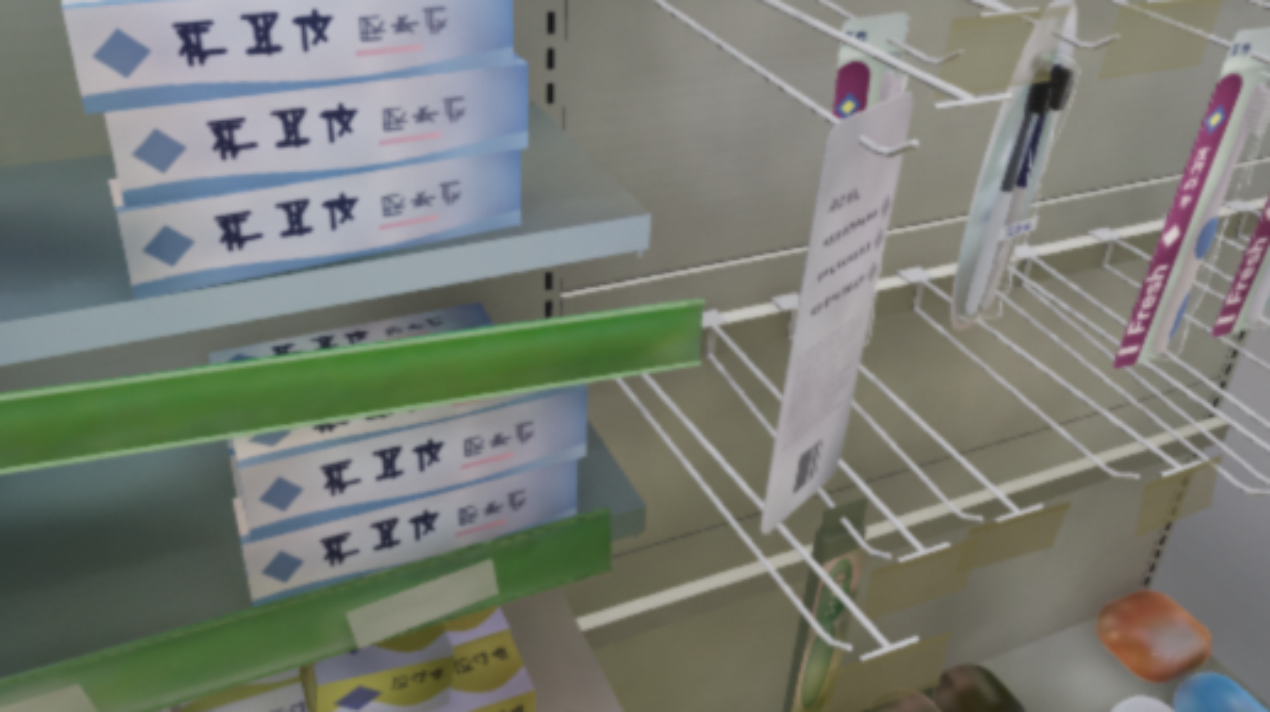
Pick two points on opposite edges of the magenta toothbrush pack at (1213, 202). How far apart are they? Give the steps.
Actual size ≈ 4.0 cm
Opposite edges: (1176, 189), (1236, 210)
Apparent size = √((1236 − 1176)² + (210 − 189)²) = 64 px
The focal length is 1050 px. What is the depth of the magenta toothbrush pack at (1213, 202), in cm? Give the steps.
Distance from the camera = focal length × actual size ÷ apparent size = 1050 × 4.0 ÷ 64 = 65.6 cm
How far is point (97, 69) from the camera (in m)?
0.441
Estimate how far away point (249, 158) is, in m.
0.485
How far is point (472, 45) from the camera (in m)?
0.509
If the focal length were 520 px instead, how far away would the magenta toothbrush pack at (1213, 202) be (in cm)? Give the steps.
Distance from the camera = focal length × actual size ÷ apparent size = 520 × 4.0 ÷ 64 = 32.5 cm
